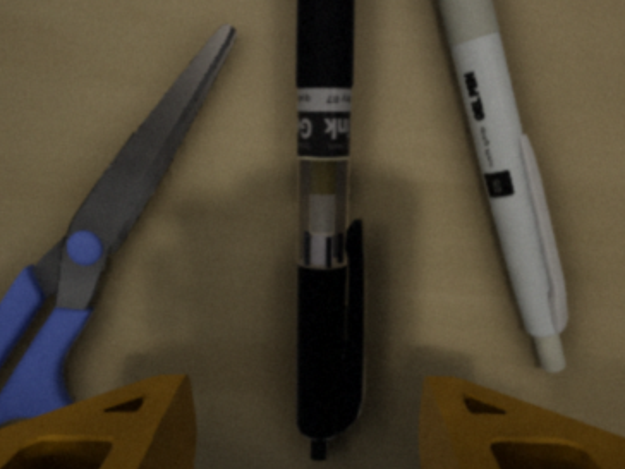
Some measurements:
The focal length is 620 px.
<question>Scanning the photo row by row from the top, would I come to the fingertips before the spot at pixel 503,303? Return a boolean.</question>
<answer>False.</answer>
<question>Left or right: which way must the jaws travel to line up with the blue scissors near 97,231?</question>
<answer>Left.</answer>
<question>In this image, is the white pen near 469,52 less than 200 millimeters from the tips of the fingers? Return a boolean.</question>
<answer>True</answer>
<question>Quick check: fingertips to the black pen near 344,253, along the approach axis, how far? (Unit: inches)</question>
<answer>About 2.0 inches.</answer>
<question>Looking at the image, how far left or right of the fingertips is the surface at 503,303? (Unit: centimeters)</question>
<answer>4.7 centimeters to the right.</answer>
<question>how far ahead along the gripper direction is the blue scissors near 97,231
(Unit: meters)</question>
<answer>About 0.056 meters.</answer>
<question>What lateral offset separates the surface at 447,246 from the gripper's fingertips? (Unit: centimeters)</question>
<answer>3.3 centimeters to the right.</answer>
